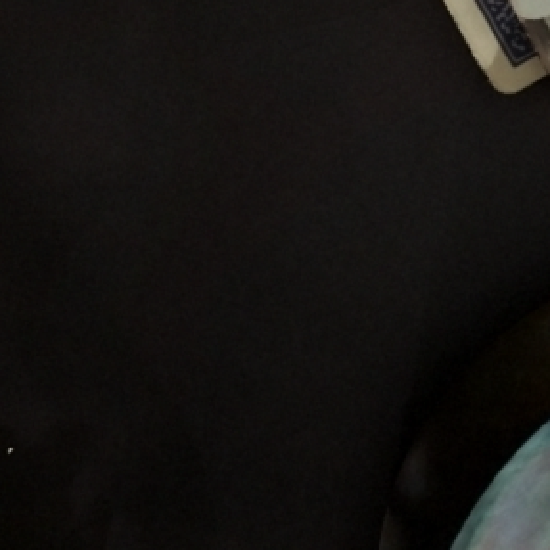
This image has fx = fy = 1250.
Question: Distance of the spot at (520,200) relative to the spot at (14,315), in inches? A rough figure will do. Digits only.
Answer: 4

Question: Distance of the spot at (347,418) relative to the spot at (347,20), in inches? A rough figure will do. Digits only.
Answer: 4

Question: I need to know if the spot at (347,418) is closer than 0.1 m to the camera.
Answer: No.

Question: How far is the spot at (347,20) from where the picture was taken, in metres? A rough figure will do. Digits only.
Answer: 0.26

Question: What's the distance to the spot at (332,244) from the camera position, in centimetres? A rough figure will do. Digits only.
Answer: 28

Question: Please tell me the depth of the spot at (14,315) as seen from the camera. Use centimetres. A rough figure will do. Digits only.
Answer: 27

